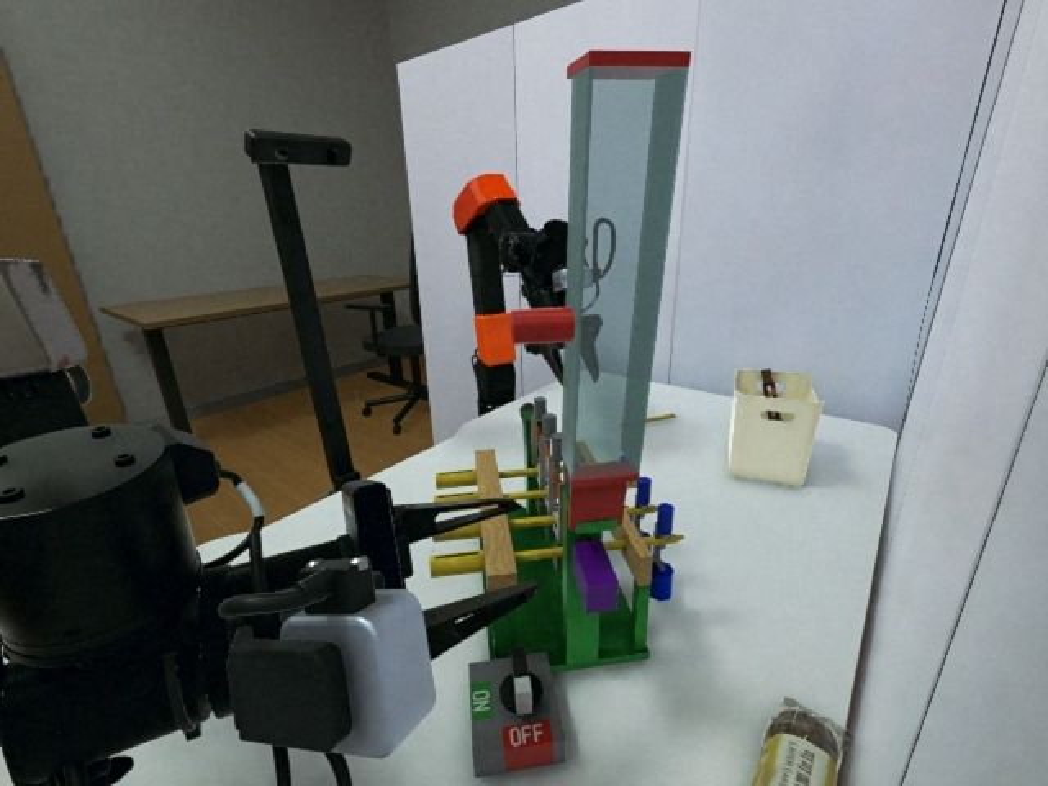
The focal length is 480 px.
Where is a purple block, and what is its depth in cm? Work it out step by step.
Pixel: (590, 587)
Edge pixels: (585, 542), (606, 610)
Apparent size = √((606 − 585)² + (610 − 542)²) = 71 px
True size ≈ 4.4 cm
Distance from the camera = focal length × true size / apparent size = 480 × 4.4 / 71 = 29.7 cm
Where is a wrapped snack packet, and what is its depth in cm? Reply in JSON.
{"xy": [788, 757], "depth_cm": 28.5}
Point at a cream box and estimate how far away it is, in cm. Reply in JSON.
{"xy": [763, 457], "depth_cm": 62.2}
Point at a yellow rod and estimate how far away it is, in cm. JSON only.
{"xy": [472, 559], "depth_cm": 37.1}
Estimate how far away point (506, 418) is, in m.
0.865
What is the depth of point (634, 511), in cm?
43.2
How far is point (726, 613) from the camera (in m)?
0.431
